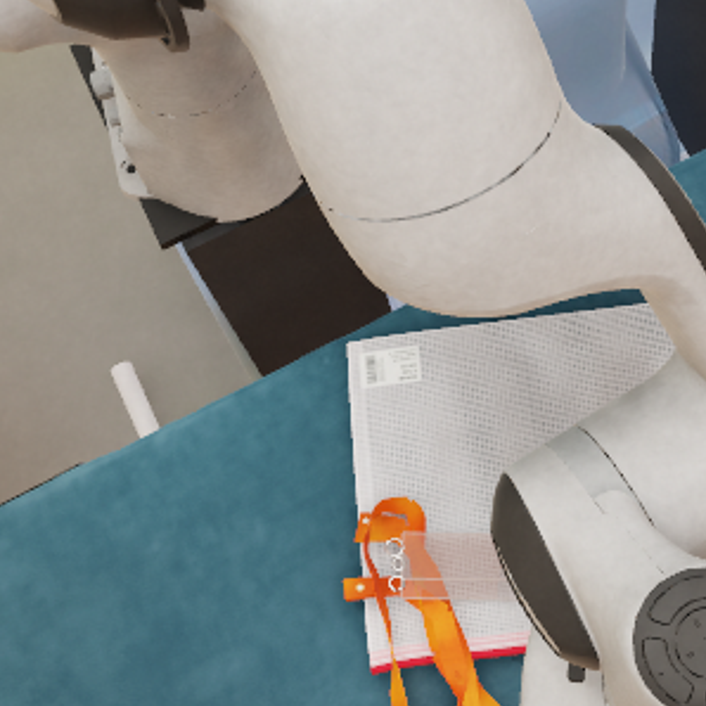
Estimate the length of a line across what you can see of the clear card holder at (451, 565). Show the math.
True span ≈ 4.6 cm
Edges: (450, 599), (452, 533)
Span in the image = √((452 - 450)² + (599 - 533)²) = 66 px
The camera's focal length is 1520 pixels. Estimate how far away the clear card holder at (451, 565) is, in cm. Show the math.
Distance = focal length × true span / span in the image = 1520 × 4.6 / 66 = 105.9 cm
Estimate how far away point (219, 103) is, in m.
1.061
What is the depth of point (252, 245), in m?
1.227
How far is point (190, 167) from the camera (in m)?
1.132
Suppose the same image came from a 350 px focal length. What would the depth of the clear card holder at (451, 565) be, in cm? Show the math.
Distance = focal length × true span / span in the image = 350 × 4.6 / 66 = 24.4 cm
